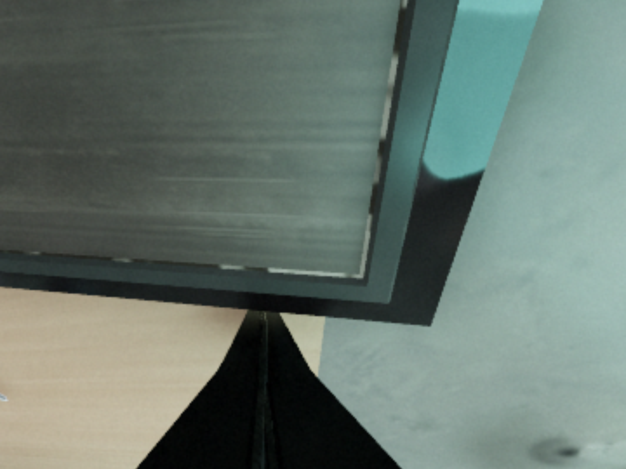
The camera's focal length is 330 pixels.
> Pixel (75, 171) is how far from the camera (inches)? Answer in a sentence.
The estimated depth of pixel (75, 171) from the camera is 2.3 inches.
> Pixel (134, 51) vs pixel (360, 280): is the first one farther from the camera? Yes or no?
no
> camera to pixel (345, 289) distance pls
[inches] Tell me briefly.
The image puts pixel (345, 289) at a depth of 2.9 inches.
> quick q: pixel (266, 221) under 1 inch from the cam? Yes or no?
no
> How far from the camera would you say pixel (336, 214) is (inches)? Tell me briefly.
Pixel (336, 214) is at a depth of 2.5 inches.
